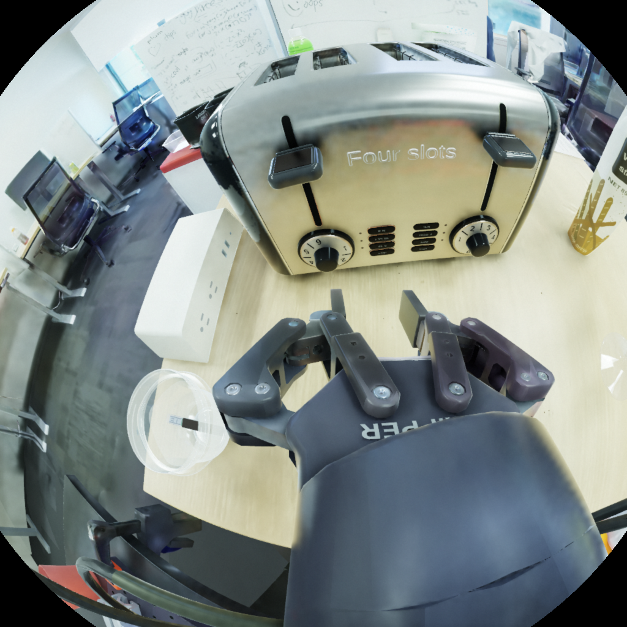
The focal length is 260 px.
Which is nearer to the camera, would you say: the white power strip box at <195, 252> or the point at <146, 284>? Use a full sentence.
Of the white power strip box at <195, 252> and the point at <146, 284>, nearest the camera position is the white power strip box at <195, 252>.
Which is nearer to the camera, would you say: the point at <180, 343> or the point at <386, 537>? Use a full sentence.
Of the point at <180, 343> and the point at <386, 537>, nearest the camera position is the point at <386, 537>.
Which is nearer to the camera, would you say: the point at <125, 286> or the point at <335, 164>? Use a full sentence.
Of the point at <125, 286> and the point at <335, 164>, nearest the camera position is the point at <335, 164>.
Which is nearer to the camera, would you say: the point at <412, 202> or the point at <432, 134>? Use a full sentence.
Of the point at <412, 202> and the point at <432, 134>, nearest the camera position is the point at <432, 134>.
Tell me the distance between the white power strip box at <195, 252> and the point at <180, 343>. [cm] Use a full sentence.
The direct distance between the white power strip box at <195, 252> and the point at <180, 343> works out to 10.1 cm.
